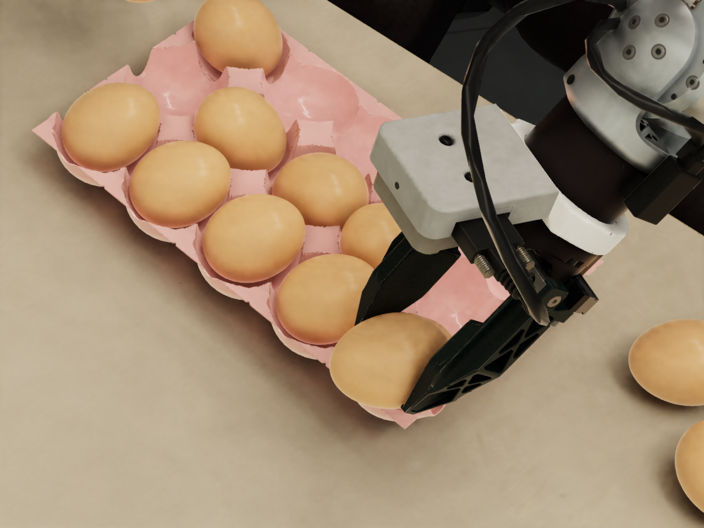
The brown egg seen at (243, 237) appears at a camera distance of 101.9 cm.
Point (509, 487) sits 100.3 cm from the camera.
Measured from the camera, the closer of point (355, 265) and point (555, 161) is point (555, 161).
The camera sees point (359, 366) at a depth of 91.8 cm.
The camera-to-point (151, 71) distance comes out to 111.7 cm.
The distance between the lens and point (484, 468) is 100.8 cm.
